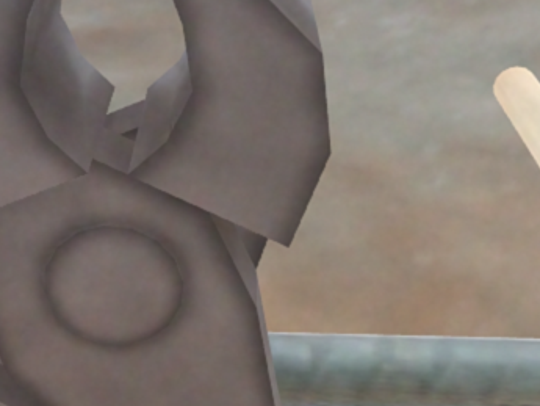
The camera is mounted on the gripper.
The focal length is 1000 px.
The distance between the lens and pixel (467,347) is 0.144 m.
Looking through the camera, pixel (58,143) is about 0.070 m away.
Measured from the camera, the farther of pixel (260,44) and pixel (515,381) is pixel (515,381).
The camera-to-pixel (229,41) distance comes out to 0.066 m.
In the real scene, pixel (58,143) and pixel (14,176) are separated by 0.004 m, point to point.
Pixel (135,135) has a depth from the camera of 0.079 m.
